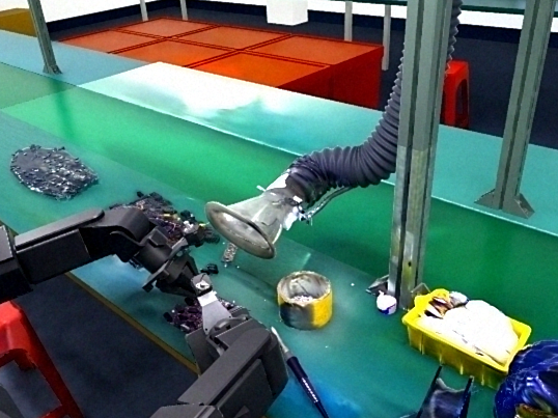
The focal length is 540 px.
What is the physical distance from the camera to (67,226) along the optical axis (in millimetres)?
886

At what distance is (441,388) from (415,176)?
31.1 centimetres

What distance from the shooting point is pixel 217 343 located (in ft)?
2.38

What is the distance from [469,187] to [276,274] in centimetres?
55.8

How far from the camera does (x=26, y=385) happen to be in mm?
1822

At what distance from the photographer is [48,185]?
1404 mm

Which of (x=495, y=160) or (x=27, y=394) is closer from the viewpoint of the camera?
(x=495, y=160)

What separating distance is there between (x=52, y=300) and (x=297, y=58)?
5.110 feet

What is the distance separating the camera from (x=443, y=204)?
1252 millimetres

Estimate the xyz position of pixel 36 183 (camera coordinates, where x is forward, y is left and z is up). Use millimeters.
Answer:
(1430, 645, 69)

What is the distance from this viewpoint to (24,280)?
0.86m

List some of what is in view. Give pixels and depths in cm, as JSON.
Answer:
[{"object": "grey metal post", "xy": [408, 271], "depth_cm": 89.6}, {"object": "dark blue bag", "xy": [528, 380], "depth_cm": 68.0}, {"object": "soldering iron", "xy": [306, 387], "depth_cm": 78.1}, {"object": "yellow bin", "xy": [487, 370], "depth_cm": 77.0}]

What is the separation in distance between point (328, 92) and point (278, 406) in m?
2.01

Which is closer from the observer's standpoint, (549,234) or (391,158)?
(391,158)

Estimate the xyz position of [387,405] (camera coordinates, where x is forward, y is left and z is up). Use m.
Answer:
(0.764, -0.153, -0.277)

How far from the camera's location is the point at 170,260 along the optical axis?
0.90 meters

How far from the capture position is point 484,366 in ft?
2.53

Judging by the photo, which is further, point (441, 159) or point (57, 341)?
point (57, 341)
